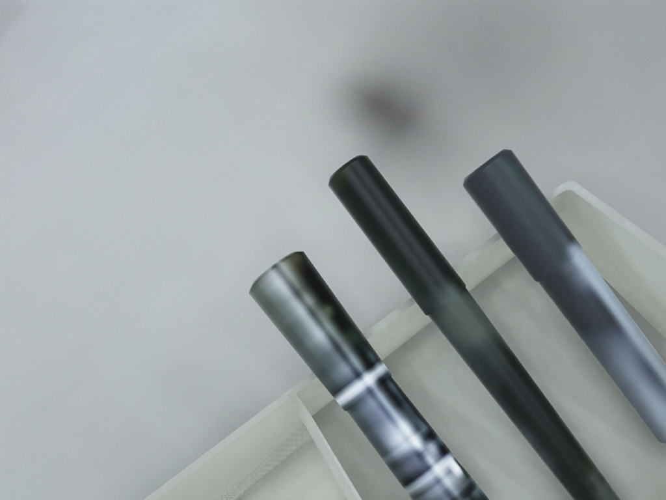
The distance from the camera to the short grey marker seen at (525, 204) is 0.315 m.
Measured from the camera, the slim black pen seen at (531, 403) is 0.314 m away.
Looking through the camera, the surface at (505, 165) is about 0.316 m away.
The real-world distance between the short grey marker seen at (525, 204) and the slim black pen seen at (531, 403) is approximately 0.054 m.
